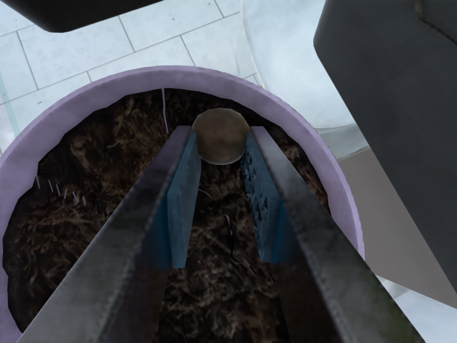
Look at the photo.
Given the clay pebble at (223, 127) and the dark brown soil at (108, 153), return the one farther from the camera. dark brown soil
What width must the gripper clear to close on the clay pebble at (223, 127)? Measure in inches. 0.8
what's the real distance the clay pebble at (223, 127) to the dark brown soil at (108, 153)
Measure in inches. 2.6
